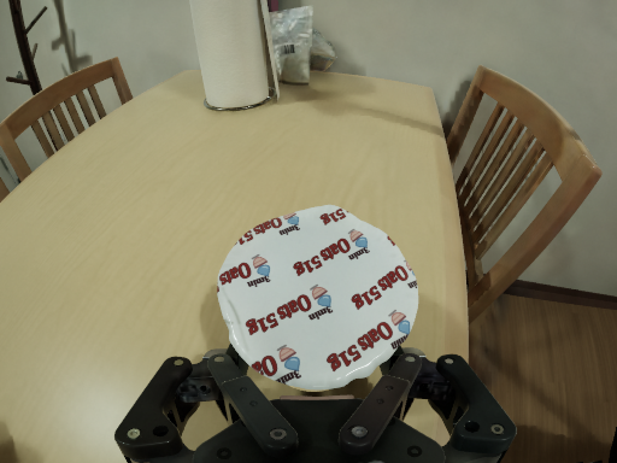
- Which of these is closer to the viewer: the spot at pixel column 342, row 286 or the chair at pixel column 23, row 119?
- The spot at pixel column 342, row 286 is the nearer one.
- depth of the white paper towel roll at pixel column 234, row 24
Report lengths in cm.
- 40.7 centimetres or so.
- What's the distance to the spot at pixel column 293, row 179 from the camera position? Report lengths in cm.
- 36.4 centimetres from the camera.
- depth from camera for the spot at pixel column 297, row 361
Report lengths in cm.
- Looks like 11.8 centimetres.
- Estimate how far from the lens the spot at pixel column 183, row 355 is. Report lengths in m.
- Somewhere near 0.205 metres.
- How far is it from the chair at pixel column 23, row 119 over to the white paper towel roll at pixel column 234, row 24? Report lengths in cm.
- About 61.4 centimetres apart.
